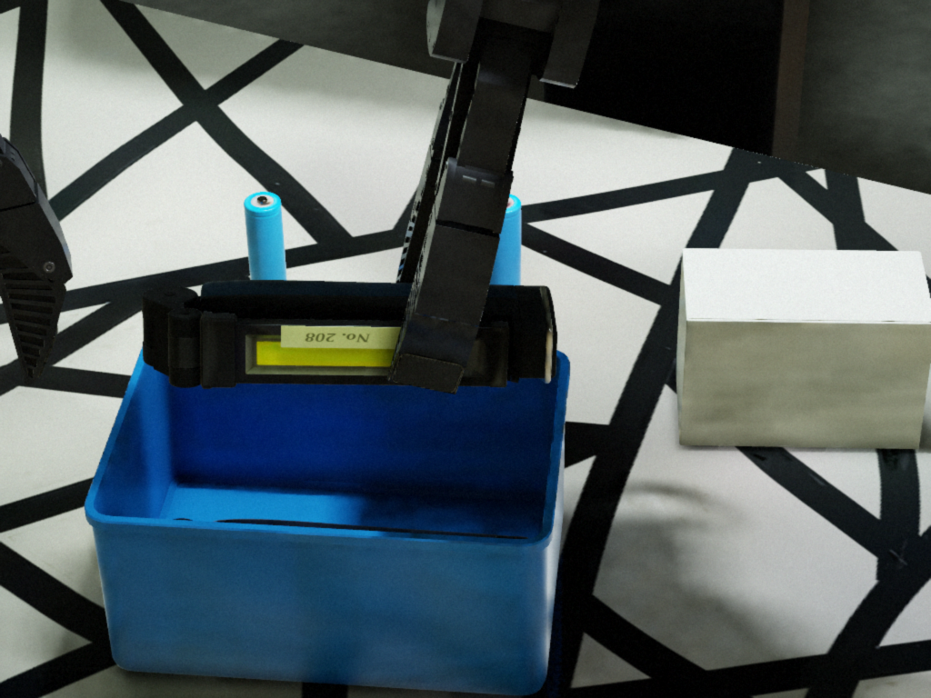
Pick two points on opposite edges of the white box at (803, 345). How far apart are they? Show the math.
Real size ≈ 9.2 cm
Edge pixels: (802, 447), (804, 250)
Size in the image = sqrt((804 - 802)^2 + (447 - 250)^2) = 197 px
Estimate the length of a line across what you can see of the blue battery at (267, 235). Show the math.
Real size ≈ 1.8 cm
Edge pixels: (246, 238), (283, 234)
Size in the image = sqrt((283 - 246)^2 + (238 - 234)^2) = 37 px
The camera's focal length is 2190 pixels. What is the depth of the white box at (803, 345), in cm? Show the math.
Depth = focal length * real size / size in the image = 2190 * 9.2 / 197 = 102.3 cm
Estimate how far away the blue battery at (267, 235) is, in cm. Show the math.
Depth = focal length * real size / size in the image = 2190 * 1.8 / 37 = 106.5 cm
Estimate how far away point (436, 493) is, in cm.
99.8
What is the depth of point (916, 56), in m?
2.739
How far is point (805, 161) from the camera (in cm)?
254.6
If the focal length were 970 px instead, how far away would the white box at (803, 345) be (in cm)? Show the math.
Depth = focal length * real size / size in the image = 970 * 9.2 / 197 = 45.3 cm
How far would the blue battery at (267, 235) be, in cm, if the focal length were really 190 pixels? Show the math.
Depth = focal length * real size / size in the image = 190 * 1.8 / 37 = 9.2 cm
